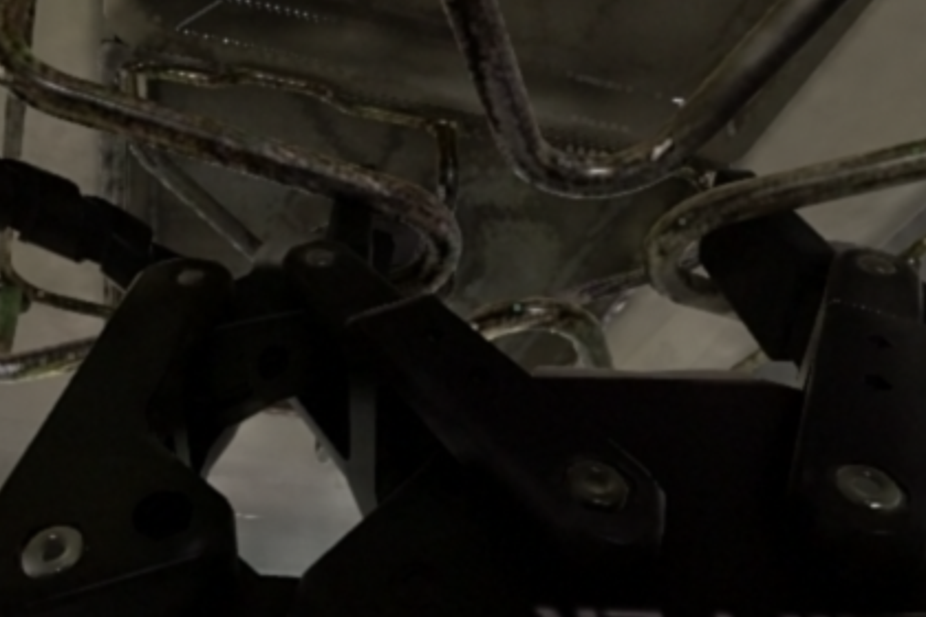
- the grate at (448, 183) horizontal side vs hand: left
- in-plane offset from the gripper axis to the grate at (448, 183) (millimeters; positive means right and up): (-13, -31)
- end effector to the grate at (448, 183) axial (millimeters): 75
